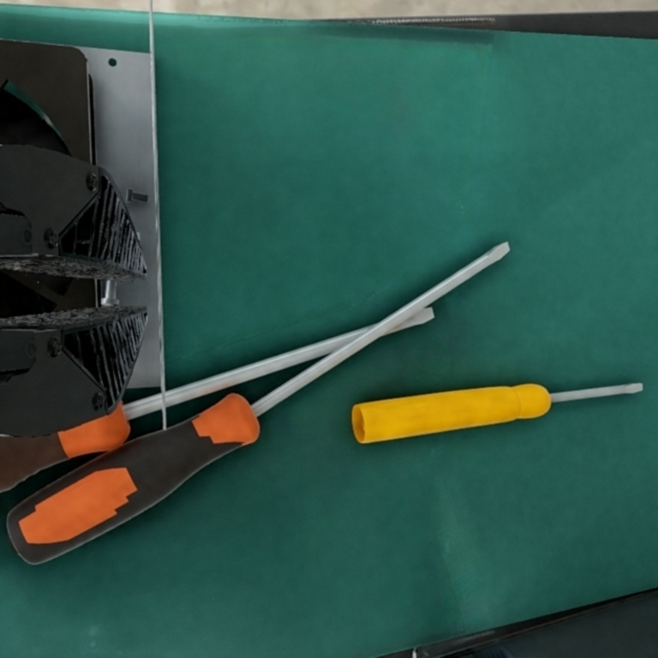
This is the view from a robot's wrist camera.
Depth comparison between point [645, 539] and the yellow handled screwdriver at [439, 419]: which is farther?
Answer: Point [645, 539], I'd say.
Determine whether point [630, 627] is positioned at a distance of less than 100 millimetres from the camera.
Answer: no
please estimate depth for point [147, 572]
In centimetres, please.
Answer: Maybe 25.5 centimetres.
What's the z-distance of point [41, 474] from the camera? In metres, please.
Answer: It's 0.240 metres away.
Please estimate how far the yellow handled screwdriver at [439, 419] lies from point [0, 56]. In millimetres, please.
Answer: Estimated: 229 millimetres.
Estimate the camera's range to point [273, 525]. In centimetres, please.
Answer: Roughly 27.0 centimetres from the viewpoint.
